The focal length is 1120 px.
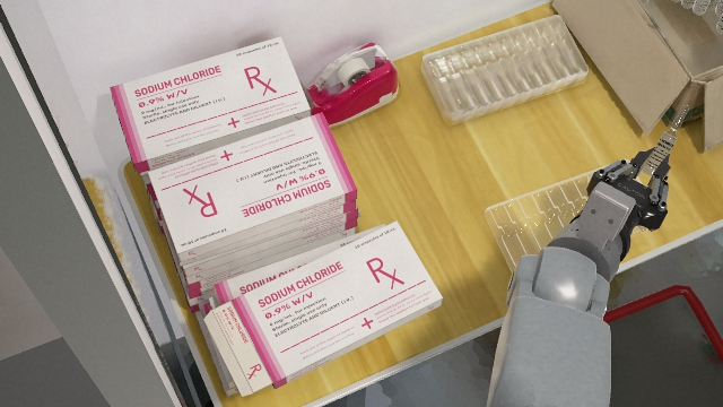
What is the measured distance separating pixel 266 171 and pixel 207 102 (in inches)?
4.44

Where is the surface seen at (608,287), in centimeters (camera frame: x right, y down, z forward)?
(24.7, 8.4, 112.1)

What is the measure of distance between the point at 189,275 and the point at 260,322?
0.349ft

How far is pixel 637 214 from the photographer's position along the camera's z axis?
1237mm

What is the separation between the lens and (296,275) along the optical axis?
49.02 inches

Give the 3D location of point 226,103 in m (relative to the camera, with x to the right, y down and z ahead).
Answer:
(-0.154, -0.114, 1.281)

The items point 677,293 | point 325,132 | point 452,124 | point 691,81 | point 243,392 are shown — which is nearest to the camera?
point 243,392

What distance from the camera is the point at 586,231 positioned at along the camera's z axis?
114.6 cm

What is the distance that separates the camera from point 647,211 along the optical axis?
1.241 metres

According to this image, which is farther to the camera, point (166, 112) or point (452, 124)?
point (452, 124)

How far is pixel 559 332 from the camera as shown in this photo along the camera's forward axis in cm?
100.0

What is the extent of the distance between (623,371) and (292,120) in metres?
0.866

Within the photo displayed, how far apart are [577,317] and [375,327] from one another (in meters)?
0.264

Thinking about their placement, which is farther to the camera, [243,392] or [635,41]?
[635,41]

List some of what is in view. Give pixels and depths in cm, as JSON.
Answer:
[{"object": "plastic vial tray", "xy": [503, 58], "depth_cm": 150.9}, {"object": "stacked medication box", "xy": [198, 187], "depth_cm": 123.5}]

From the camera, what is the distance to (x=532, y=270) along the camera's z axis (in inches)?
43.91

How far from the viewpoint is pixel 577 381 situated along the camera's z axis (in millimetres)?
940

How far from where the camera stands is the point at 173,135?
1.263 m
